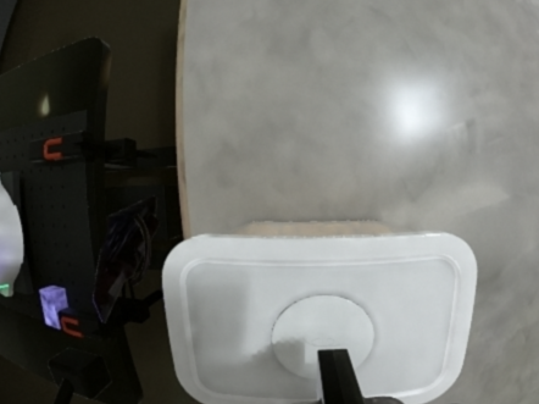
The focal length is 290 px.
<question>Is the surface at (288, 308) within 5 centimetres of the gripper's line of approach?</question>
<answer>yes</answer>
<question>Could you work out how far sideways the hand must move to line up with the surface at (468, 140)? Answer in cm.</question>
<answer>17.6 centimetres right</answer>
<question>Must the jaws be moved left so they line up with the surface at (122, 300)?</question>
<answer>yes</answer>
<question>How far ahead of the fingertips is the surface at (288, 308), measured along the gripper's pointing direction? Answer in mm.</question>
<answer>32 millimetres</answer>
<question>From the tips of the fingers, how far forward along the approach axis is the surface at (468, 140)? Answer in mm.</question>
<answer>188 millimetres</answer>
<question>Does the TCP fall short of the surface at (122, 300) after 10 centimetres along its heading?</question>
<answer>yes</answer>
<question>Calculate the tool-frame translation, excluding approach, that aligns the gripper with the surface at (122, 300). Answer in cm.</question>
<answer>26.6 centimetres left and 9.8 centimetres down</answer>
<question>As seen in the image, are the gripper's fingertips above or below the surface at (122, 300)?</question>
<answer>below</answer>
